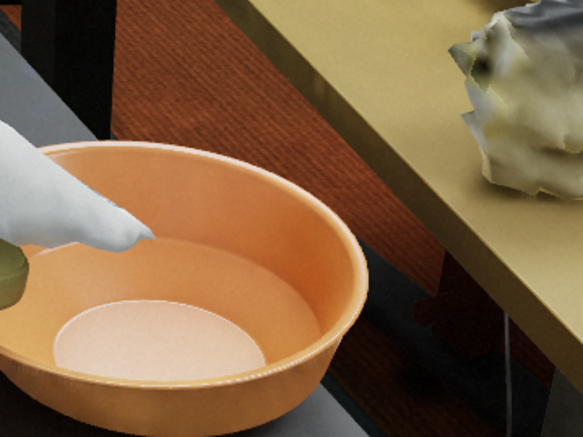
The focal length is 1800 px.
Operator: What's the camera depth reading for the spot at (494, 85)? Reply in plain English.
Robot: From the look of it, the spot at (494, 85) is 95.2 cm from the camera.
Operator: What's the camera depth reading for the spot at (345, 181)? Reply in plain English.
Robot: From the look of it, the spot at (345, 181) is 246.3 cm from the camera.
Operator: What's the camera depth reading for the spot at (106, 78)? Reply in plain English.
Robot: From the look of it, the spot at (106, 78) is 163.6 cm from the camera.
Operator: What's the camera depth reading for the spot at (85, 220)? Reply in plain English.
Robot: From the look of it, the spot at (85, 220) is 62.3 cm from the camera.
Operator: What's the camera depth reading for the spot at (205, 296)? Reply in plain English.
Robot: From the look of it, the spot at (205, 296) is 77.7 cm from the camera.
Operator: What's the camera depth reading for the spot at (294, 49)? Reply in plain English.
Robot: From the look of it, the spot at (294, 49) is 112.0 cm from the camera.
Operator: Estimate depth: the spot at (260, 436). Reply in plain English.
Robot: The distance between the lens and the spot at (260, 436) is 71.6 cm.
